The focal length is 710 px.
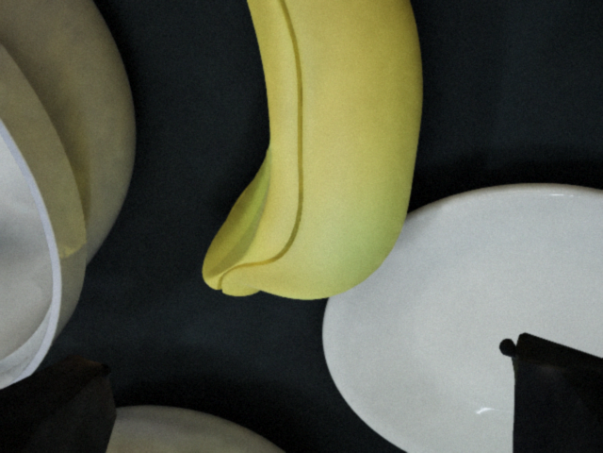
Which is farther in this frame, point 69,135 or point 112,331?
point 112,331

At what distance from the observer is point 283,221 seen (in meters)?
0.138

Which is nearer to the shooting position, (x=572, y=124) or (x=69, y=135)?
(x=69, y=135)

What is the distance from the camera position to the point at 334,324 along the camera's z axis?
0.183 meters

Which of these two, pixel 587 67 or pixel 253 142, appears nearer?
pixel 587 67

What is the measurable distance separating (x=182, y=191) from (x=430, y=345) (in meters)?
0.079

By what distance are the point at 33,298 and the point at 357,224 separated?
0.298 feet

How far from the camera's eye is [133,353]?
0.223m

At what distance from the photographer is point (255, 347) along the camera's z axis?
0.691 ft

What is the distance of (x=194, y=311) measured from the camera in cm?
20.7

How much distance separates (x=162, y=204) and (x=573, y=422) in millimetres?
137

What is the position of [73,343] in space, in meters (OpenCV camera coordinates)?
(-0.073, 0.037, 0.225)

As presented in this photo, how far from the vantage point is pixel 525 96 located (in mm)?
151

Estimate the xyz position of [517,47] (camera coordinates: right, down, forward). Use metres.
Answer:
(0.045, -0.037, 0.146)

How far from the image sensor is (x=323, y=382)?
21.3cm

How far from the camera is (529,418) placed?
0.076 metres

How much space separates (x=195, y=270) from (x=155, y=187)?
0.090 ft

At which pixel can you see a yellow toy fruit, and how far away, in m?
(331, 203), 0.133 m
